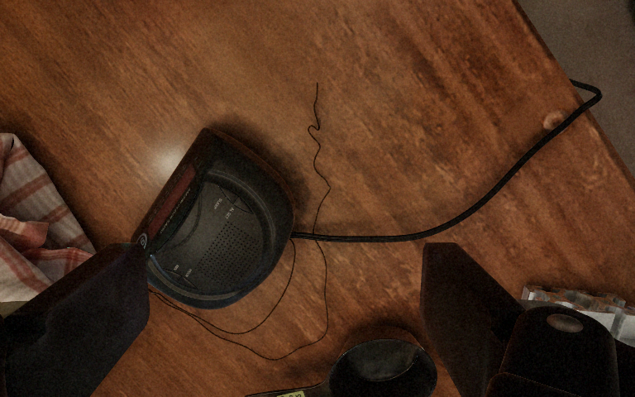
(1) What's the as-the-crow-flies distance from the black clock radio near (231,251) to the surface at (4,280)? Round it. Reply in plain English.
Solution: distance from the black clock radio near (231,251) to the surface at (4,280) is roughly 0.16 metres
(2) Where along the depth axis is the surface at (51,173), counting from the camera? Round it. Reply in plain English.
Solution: The surface at (51,173) has a depth from the camera of 0.35 metres.
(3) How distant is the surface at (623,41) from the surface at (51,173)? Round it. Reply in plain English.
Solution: Going straight from the surface at (51,173) to the surface at (623,41) covers 1.27 metres.
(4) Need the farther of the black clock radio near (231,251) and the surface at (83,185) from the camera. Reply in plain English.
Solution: Between the surface at (83,185) and the black clock radio near (231,251), the one that lies farther from the camera is the surface at (83,185).
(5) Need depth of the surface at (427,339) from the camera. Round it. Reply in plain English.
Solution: As far as I can tell, the surface at (427,339) is 0.38 metres from the camera.
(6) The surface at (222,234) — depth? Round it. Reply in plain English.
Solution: Looking through the camera, the surface at (222,234) is about 0.30 metres away.
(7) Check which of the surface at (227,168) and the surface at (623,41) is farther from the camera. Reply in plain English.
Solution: In this photo, of the surface at (227,168) and the surface at (623,41), the more distant one is the surface at (623,41).
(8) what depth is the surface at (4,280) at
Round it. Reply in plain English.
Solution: In this image, the depth of the surface at (4,280) is roughly 0.29 metres.
